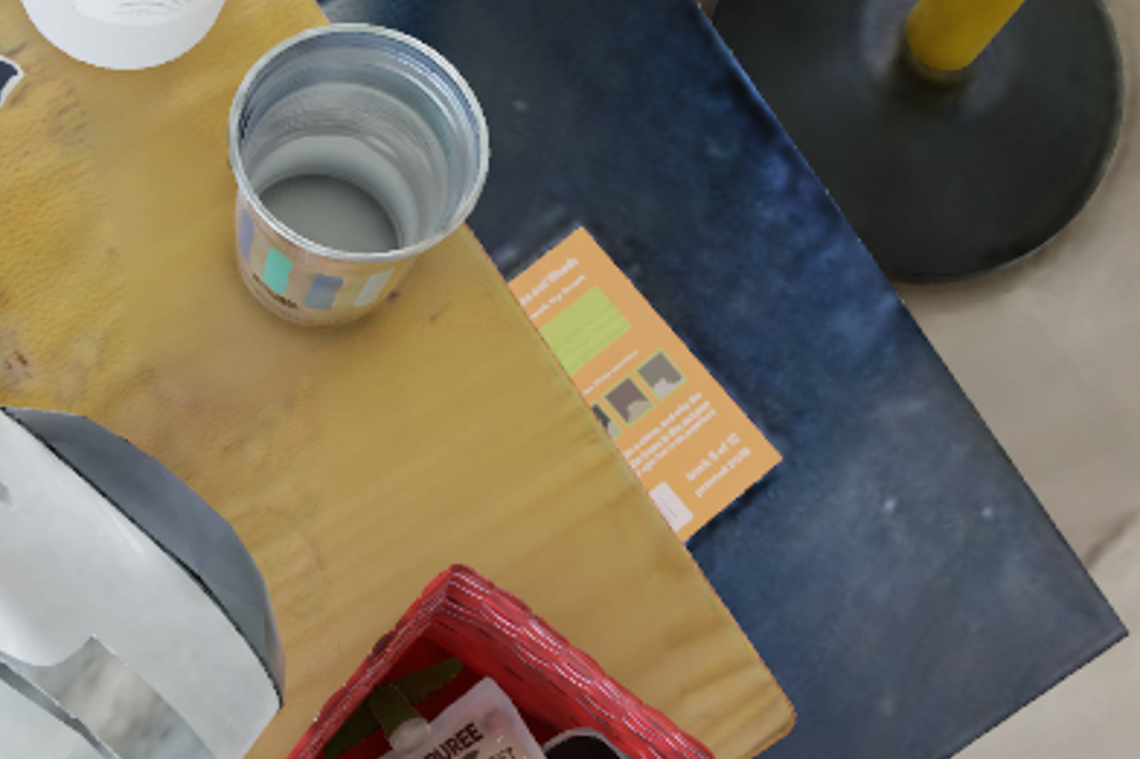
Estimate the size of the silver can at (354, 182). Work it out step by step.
Physical size ≈ 9.5 cm
Opposite edges: (247, 75), (424, 252)
Size in the image = sqrt((424 - 247)^2 + (252 - 75)^2) = 250 px
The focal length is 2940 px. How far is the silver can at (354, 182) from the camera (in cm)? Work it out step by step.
Distance from the camera = focal length * physical size / size in the image = 2940 * 9.5 / 250 = 111.7 cm
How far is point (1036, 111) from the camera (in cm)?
233.3
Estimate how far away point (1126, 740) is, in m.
2.260
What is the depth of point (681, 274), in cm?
184.6
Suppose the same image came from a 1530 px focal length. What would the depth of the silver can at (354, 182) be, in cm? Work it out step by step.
Distance from the camera = focal length * physical size / size in the image = 1530 * 9.5 / 250 = 58.1 cm
